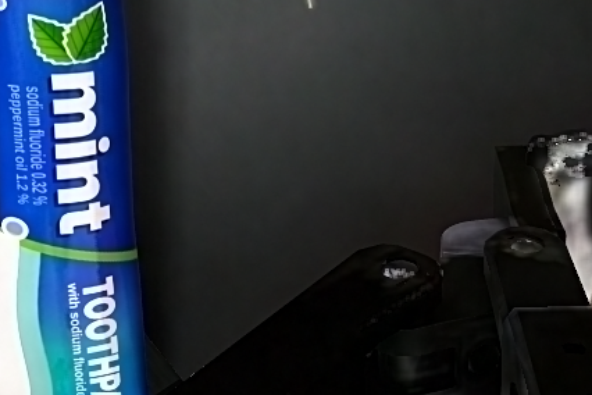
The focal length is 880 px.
jaw tips to the blue toothpaste tube at [61, 206] forward along the gripper's axis (cm): 3.1
L/R of the blue toothpaste tube at [61, 206] w.r.t. gripper: left
gripper-frame up/down to the blue toothpaste tube at [61, 206] (cm; count up as positive): -1.9
